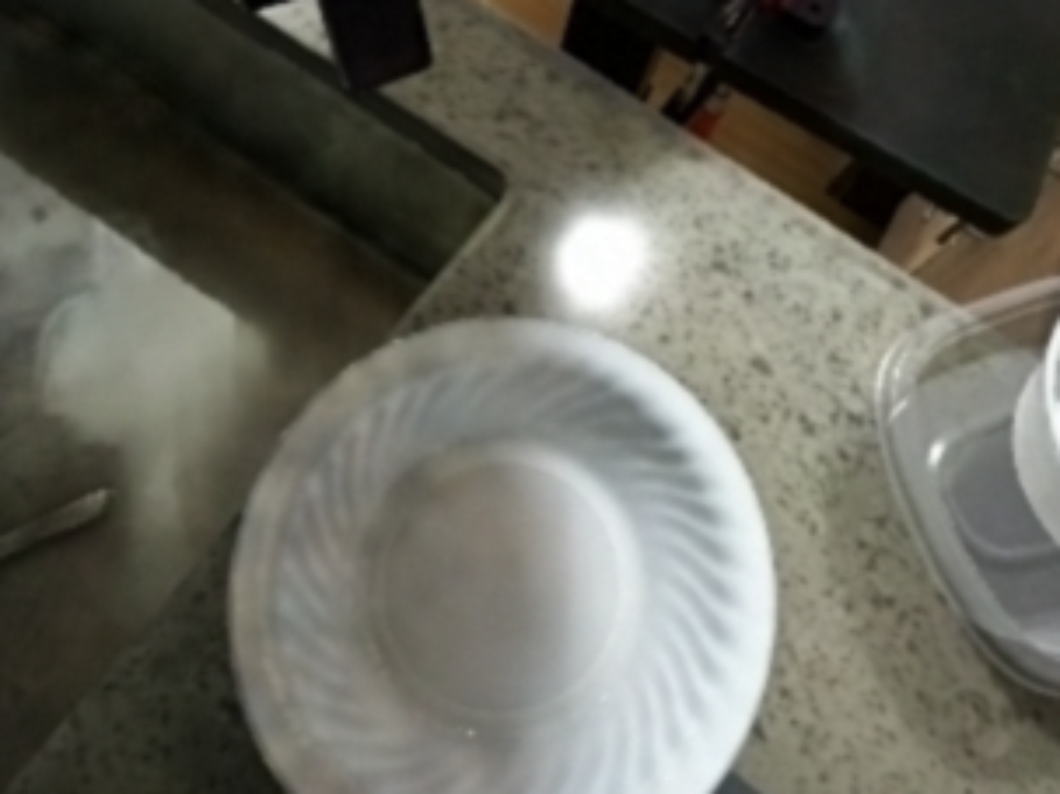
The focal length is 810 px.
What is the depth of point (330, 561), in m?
0.28
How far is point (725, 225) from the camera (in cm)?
39.9
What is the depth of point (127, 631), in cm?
41.2
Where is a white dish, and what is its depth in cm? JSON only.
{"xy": [498, 732], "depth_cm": 28.2}
